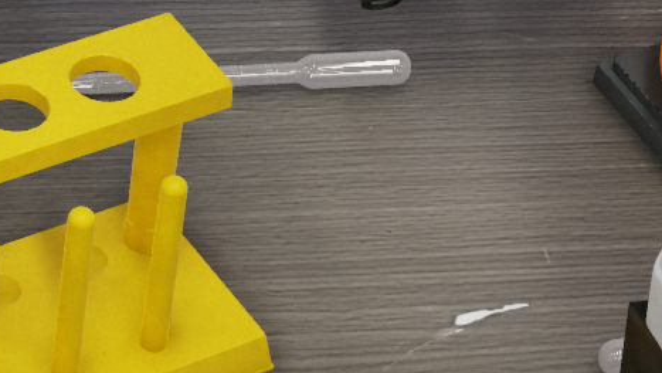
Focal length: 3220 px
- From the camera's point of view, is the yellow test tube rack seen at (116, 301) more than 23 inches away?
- yes
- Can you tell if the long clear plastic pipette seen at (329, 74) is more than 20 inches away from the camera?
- yes
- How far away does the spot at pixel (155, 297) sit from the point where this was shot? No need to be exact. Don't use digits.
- thirty-nine inches
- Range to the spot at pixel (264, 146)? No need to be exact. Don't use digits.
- forty-four inches
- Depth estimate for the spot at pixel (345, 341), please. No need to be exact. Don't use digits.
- forty-one inches
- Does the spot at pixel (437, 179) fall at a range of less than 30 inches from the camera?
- no
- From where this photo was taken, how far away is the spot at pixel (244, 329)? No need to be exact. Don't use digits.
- forty inches
